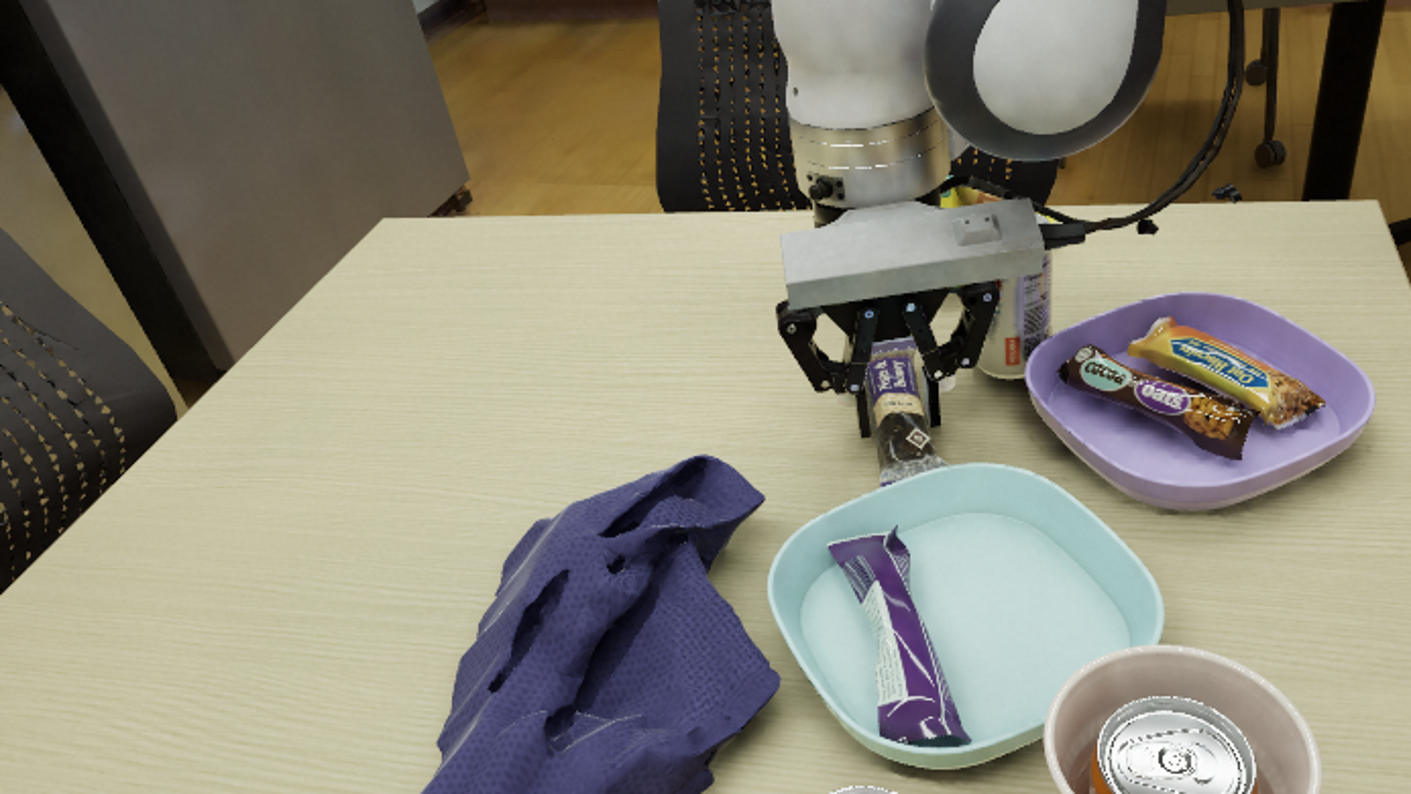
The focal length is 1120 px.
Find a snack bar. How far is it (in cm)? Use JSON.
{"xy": [1102, 377], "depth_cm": 71.4}
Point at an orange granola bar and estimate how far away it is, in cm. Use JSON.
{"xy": [1210, 355], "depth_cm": 71.7}
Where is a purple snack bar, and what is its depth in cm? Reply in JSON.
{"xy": [884, 597], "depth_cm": 58.0}
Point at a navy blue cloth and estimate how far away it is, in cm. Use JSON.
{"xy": [603, 613], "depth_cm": 58.4}
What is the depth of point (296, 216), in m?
2.237
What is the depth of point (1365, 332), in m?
0.763
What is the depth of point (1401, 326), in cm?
76.3
